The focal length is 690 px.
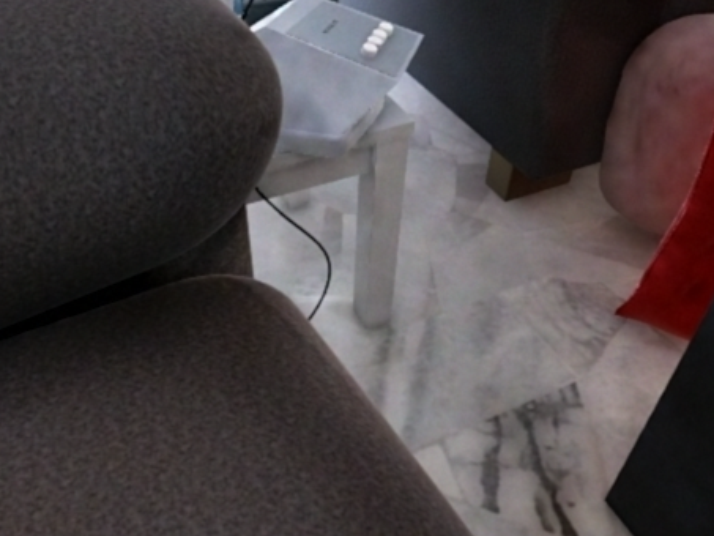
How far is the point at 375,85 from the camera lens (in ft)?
2.21

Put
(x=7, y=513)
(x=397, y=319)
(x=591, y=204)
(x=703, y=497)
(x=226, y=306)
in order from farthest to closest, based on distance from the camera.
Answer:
(x=591, y=204), (x=397, y=319), (x=703, y=497), (x=226, y=306), (x=7, y=513)

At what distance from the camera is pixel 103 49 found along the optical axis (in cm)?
32.0

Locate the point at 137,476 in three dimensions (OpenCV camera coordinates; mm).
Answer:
(-90, 86, 278)

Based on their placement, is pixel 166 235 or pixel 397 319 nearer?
pixel 166 235

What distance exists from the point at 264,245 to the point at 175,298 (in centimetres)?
69.4

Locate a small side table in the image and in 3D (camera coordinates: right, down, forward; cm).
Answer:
(290, 169), at (-7.1, -10.4, 71.9)

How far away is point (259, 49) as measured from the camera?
39.0 cm

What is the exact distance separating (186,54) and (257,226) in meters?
0.76

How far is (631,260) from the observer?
3.506ft

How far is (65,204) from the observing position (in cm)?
30.7

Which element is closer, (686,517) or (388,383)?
(686,517)

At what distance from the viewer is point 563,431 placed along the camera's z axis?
84.8cm

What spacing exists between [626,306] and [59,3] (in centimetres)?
80.4

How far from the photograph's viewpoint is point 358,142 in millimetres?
724

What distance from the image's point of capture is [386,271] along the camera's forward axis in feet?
2.91

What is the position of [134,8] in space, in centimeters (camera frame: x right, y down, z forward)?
(-11.4, -13.4, 33.9)

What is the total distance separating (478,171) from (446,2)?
29.4 cm
